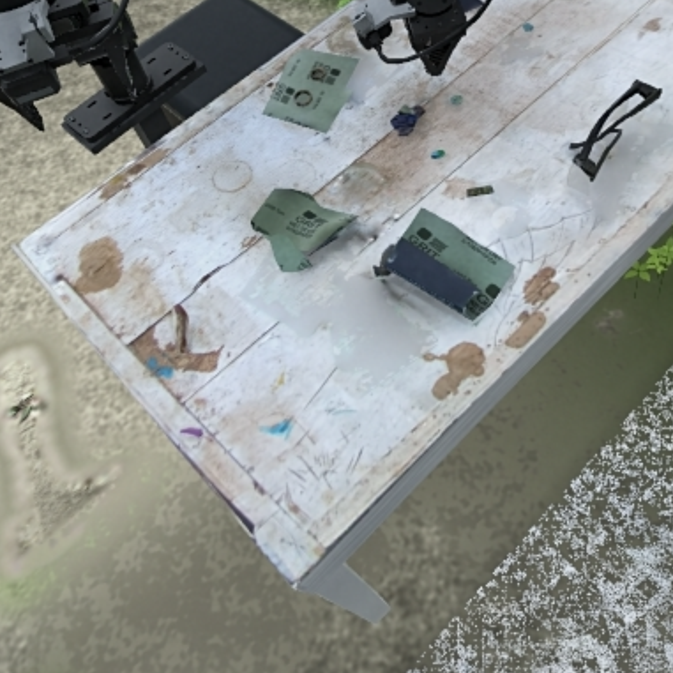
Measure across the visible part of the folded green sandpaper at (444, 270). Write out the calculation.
True size ≈ 13.2 cm
Edge pixels: (399, 240), (492, 302)
Size in pixels = √((492 - 399)² + (302 - 240)²) = 112 px
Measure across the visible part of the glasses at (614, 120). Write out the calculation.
True size ≈ 15.0 cm
Edge pixels: (568, 185), (642, 81)
Size in pixels = √((642 - 568)² + (185 - 81)²) = 128 px
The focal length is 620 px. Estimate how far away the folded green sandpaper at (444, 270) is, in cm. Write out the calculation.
Distance from the camera = focal length × true size / size in pixels = 620 × 13.2 / 112 = 73.1 cm
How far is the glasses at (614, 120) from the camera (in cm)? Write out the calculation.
Distance from the camera = focal length × true size / size in pixels = 620 × 15.0 / 128 = 72.7 cm
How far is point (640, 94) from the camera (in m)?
0.741
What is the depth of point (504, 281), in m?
0.699
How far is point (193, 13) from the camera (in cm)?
126.3
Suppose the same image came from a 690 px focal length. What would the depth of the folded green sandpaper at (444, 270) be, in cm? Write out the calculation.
Distance from the camera = focal length × true size / size in pixels = 690 × 13.2 / 112 = 81.3 cm
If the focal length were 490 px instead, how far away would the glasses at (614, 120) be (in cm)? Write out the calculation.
Distance from the camera = focal length × true size / size in pixels = 490 × 15.0 / 128 = 57.4 cm
